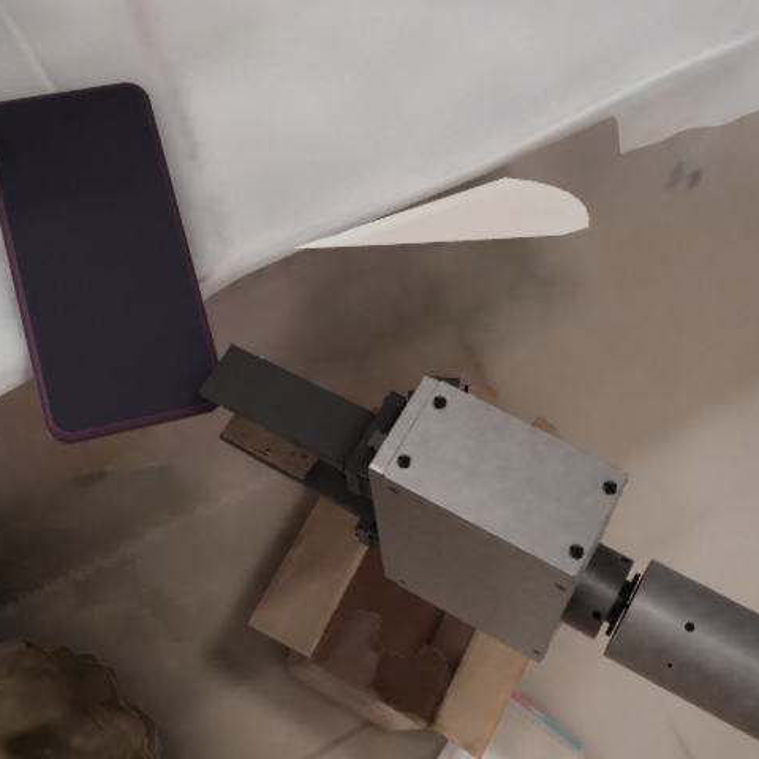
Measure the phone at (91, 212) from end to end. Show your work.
True size ≈ 16.5 cm
Opposite edges: (64, 91), (139, 428)
Size in pixels = √((139 − 64)² + (428 − 91)²) = 345 px
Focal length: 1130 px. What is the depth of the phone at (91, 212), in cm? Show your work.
Depth = focal length × true size ÷ size in pixels = 1130 × 16.5 ÷ 345 = 54.0 cm
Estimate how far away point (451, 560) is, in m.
0.452
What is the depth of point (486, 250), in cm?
112.6
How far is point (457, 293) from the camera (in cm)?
110.7
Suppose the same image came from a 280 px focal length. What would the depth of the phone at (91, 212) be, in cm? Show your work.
Depth = focal length × true size ÷ size in pixels = 280 × 16.5 ÷ 345 = 13.4 cm
